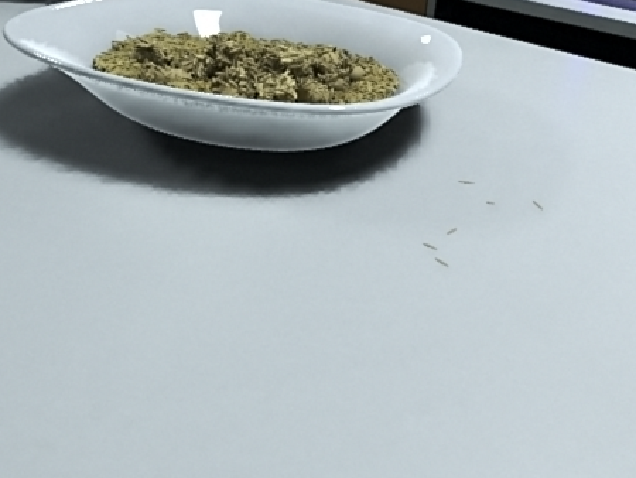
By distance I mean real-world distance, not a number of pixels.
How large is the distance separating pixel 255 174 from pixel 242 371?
11.7cm

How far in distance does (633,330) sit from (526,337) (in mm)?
38

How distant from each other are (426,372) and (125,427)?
0.076 meters

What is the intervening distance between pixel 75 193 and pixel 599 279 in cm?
19.9

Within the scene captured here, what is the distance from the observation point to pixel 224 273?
0.201 metres

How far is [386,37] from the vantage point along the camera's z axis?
367mm

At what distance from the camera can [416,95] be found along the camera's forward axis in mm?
249

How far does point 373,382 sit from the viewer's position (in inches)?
6.36

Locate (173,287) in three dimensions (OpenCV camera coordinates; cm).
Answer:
(-4.2, 1.4, 19.4)

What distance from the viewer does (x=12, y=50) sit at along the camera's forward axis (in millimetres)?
391

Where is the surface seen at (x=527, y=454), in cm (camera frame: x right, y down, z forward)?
(5.2, 5.2, 14.2)

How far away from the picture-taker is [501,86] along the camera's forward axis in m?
0.402

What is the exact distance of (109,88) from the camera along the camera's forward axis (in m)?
0.254

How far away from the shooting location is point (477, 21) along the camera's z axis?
69.8 cm

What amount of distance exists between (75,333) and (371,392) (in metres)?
0.082

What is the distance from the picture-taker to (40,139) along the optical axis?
28.2 centimetres

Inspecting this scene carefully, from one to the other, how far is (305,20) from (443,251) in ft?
0.774

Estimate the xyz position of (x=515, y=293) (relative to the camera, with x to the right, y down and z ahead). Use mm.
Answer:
(69, 18, 196)
